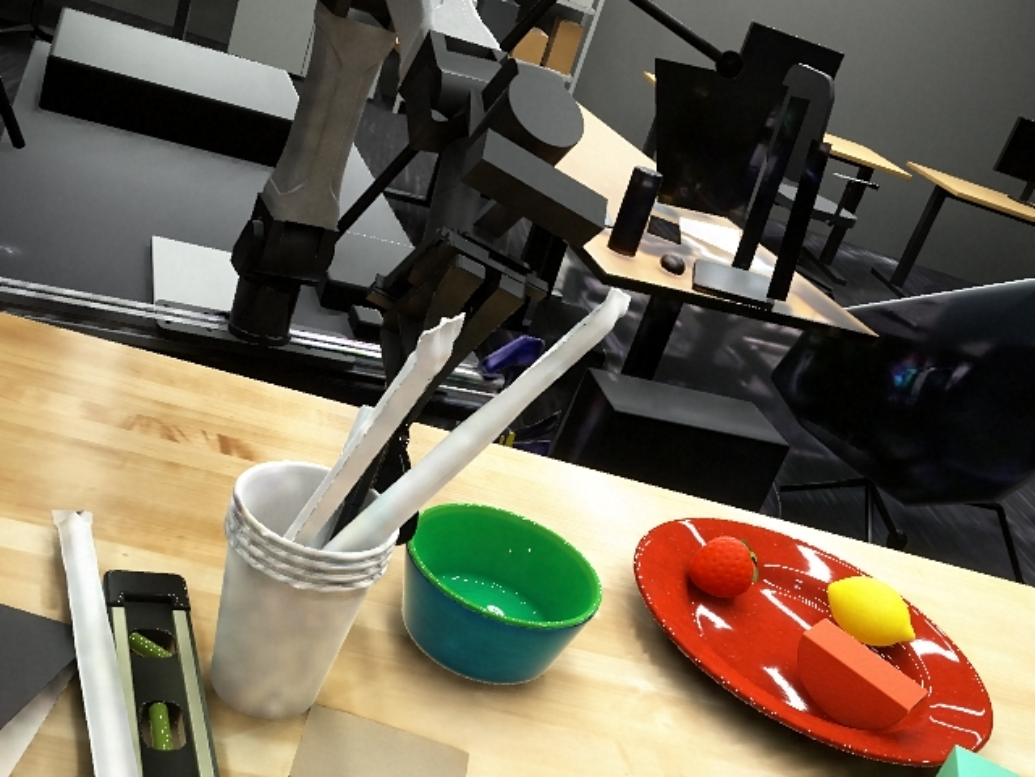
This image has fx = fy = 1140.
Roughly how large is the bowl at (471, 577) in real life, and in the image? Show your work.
Actual span ~ 10.6 cm
Edges: (404, 556), (578, 634)
Span in the image = sqrt((578 - 404)**2 + (634 - 556)**2) = 191 px
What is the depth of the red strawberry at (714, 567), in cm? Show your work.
Actual span ~ 4.6 cm
Edges: (690, 567), (756, 567)
Span in the image = 756 - 690 = 66 px
Depth = focal length * actual span / span in the image = 1140 * 4.6 / 66 = 79.5 cm
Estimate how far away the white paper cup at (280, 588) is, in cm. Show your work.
Actual span ~ 6.5 cm
Edges: (225, 570), (357, 614)
Span in the image = sqrt((357 - 225)**2 + (614 - 570)**2) = 139 px
Depth = focal length * actual span / span in the image = 1140 * 6.5 / 139 = 53.3 cm
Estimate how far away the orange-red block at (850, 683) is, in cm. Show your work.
Actual span ~ 5.0 cm
Edges: (828, 715), (873, 652)
Span in the image = sqrt((873 - 828)**2 + (715 - 652)**2) = 77 px
Depth = focal length * actual span / span in the image = 1140 * 5.0 / 77 = 74.0 cm
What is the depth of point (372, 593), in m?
0.688
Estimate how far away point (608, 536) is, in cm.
85.6
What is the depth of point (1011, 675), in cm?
87.4
